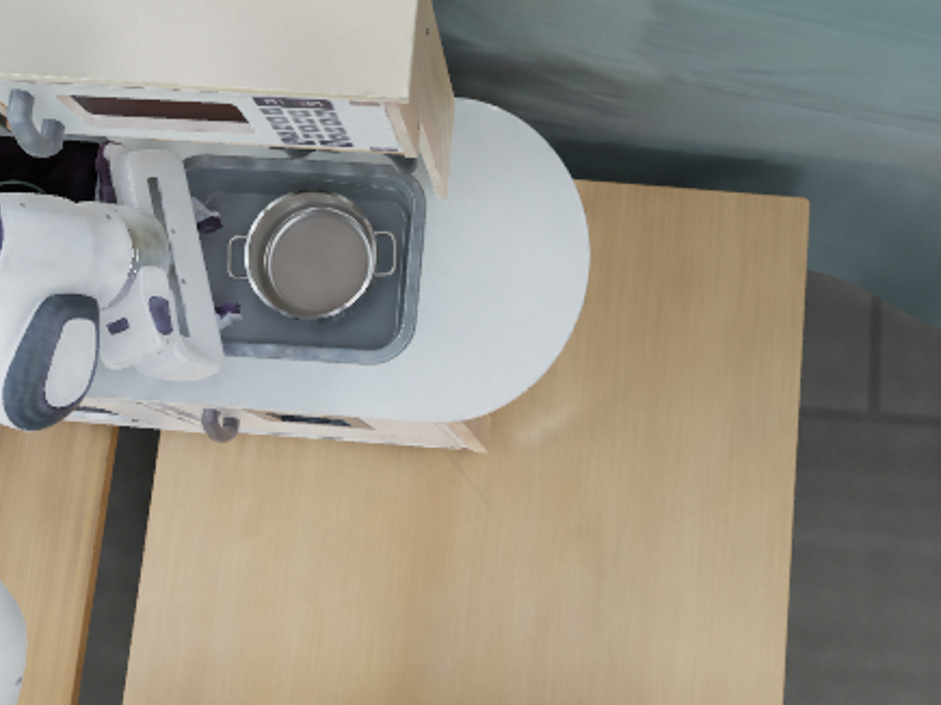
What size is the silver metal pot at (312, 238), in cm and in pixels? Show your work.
True span ≈ 12.4 cm
Edge pixels: (260, 214), (366, 298)
Apparent span = √((366 - 260)² + (298 - 214)²) = 135 px
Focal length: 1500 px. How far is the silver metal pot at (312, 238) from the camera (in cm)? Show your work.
Depth = focal length · true span / apparent span = 1500 · 12.4 / 135 = 137.8 cm
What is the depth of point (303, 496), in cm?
178.4
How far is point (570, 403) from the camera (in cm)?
179.3
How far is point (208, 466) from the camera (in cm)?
179.7
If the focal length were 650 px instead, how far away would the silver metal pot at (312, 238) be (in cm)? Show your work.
Depth = focal length · true span / apparent span = 650 · 12.4 / 135 = 59.7 cm
